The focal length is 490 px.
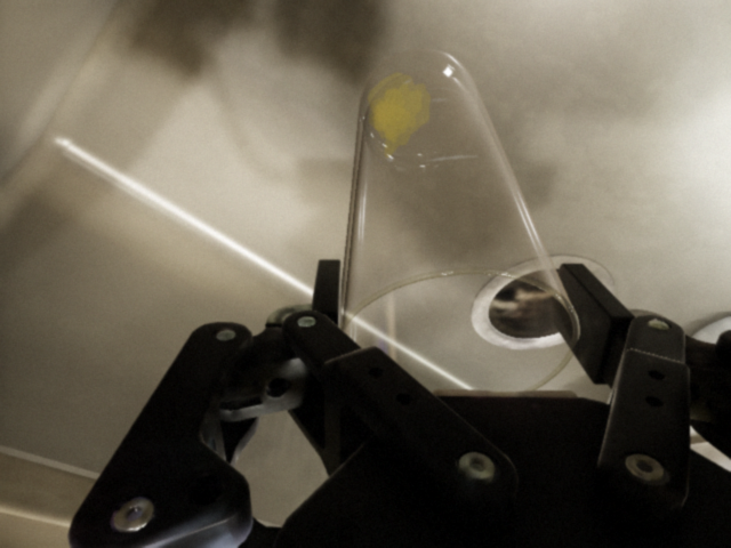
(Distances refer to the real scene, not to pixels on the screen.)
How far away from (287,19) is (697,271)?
34.5 cm

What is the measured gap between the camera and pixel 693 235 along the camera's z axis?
0.35 metres

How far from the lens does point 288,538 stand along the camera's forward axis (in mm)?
70

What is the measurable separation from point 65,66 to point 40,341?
123mm

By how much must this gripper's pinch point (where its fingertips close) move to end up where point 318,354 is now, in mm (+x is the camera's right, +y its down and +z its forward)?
(-38, 16, -67)

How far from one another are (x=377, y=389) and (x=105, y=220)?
25.7 cm

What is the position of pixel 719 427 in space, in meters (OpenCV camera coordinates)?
(0.086, 0.038, 0.120)

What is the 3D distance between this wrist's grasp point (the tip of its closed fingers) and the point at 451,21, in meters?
0.15

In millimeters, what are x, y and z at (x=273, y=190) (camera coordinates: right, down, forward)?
(-59, -54, 316)

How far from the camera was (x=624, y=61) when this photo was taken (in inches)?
10.38

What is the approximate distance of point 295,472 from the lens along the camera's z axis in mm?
288

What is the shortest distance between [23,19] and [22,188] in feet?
0.55

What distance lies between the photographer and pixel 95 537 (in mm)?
66

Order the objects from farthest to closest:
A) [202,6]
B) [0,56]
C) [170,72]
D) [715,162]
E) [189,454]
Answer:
[715,162], [170,72], [202,6], [0,56], [189,454]

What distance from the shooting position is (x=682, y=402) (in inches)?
3.44

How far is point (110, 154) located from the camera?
296 millimetres

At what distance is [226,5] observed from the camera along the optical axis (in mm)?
240

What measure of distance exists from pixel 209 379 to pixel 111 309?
0.19 meters

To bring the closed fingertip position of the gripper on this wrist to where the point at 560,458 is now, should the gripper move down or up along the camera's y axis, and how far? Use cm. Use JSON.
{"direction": "down", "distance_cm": 3.1}

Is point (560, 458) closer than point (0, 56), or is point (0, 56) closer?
point (560, 458)

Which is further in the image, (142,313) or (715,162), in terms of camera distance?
(715,162)

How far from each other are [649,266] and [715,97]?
134mm

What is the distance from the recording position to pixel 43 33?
148mm

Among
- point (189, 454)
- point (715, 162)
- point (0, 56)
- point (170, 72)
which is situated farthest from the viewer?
point (715, 162)

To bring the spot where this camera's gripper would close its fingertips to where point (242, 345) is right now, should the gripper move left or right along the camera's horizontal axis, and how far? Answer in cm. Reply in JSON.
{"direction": "left", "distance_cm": 5.5}

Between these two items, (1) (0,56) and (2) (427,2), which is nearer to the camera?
(1) (0,56)

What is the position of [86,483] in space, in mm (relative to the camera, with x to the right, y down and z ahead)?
(-121, 91, 213)
